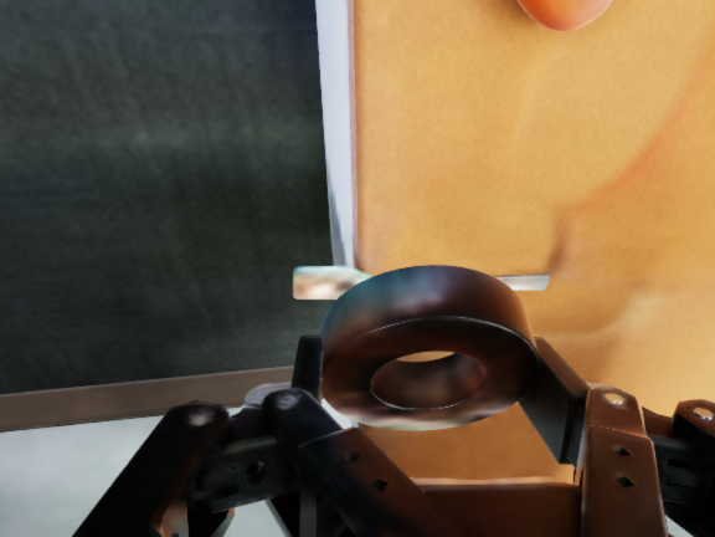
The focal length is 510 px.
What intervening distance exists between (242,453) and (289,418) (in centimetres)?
1.2

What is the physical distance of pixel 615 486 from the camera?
8.6 cm

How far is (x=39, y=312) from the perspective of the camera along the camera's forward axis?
1.016 metres

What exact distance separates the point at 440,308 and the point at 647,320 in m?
0.268

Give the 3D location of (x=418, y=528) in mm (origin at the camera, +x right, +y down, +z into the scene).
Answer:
(9, 39, 76)

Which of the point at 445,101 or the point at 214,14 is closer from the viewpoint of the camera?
the point at 445,101

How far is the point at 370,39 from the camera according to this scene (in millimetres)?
200

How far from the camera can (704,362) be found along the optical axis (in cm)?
37.7

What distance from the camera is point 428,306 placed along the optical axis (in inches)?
5.20

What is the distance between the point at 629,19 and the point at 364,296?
0.541 feet

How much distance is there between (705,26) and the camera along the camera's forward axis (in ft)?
0.689

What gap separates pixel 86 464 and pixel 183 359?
0.269m

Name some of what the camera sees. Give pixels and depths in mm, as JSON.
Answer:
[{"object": "tape roll", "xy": [459, 326], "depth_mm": 132}]

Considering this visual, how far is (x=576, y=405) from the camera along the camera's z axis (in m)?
0.131

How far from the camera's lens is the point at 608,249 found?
0.289 meters

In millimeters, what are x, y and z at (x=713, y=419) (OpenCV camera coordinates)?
(81, 34, 115)

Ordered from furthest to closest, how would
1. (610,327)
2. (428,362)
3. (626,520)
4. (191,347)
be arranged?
(191,347) → (610,327) → (428,362) → (626,520)

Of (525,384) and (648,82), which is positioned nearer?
(525,384)
